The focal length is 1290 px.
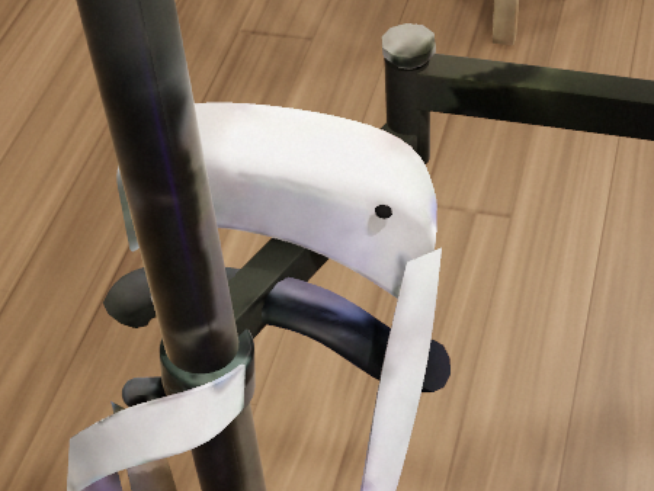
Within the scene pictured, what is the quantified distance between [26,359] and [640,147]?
1.088 metres

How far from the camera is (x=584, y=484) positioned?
1.771m

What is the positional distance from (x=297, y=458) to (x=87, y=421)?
0.321m

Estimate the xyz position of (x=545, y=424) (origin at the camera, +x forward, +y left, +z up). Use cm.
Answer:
(184.4, -31.5, -25.9)

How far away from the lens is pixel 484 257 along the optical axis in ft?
6.806

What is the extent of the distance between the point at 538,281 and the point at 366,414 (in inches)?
14.54

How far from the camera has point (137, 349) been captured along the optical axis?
199.9 centimetres

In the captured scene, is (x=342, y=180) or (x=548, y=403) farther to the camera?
(x=548, y=403)

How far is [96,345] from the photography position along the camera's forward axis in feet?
6.597

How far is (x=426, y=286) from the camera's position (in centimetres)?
59.1

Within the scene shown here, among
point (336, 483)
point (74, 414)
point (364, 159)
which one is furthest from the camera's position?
point (74, 414)

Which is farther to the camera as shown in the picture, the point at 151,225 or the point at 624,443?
the point at 624,443

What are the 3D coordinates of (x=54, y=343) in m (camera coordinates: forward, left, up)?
(2.019, 0.424, -0.153)

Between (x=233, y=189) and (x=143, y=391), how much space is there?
0.357ft

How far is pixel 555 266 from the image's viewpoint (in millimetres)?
2050

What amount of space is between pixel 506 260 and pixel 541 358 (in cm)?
20.4

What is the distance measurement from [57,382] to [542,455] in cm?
73.6

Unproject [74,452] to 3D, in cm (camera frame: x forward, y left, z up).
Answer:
(59.5, 11.6, -9.5)

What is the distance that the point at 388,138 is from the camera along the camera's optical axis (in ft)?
1.983

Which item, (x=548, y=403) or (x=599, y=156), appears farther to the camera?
(x=599, y=156)

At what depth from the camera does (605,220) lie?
2112 mm

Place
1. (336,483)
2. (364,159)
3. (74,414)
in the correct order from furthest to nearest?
(74,414), (336,483), (364,159)

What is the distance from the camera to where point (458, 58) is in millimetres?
672
